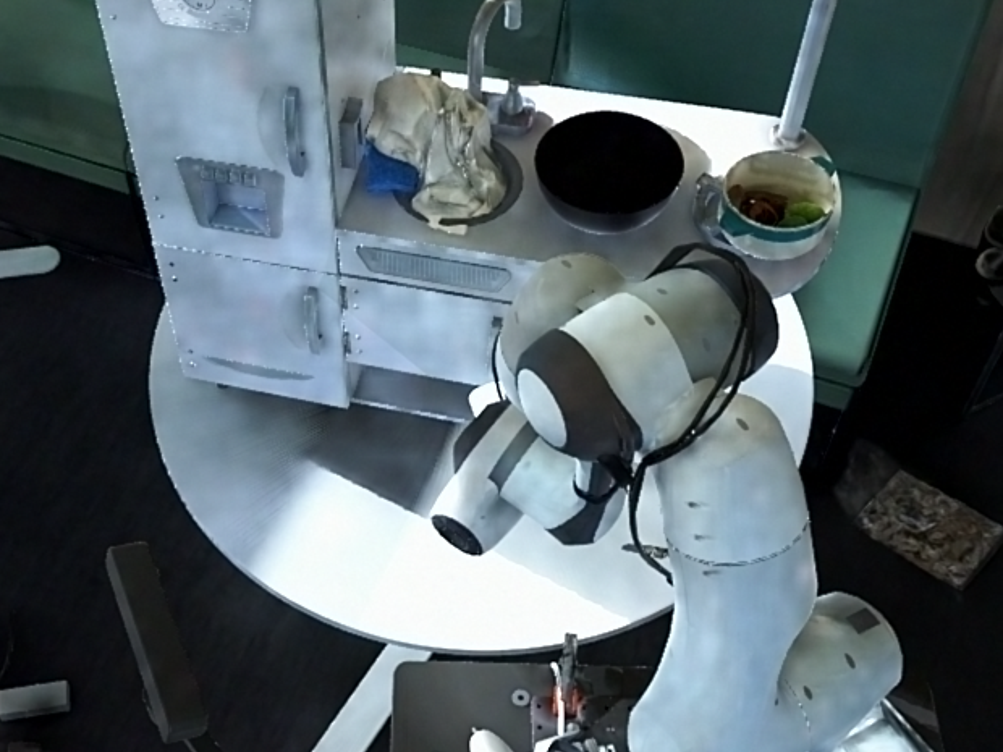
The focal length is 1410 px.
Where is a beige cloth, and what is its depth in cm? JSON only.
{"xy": [440, 154], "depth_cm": 173.4}
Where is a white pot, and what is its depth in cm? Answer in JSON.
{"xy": [777, 177], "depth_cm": 165.6}
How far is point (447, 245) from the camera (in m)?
1.701
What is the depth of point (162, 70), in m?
1.602
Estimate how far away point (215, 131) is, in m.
1.659
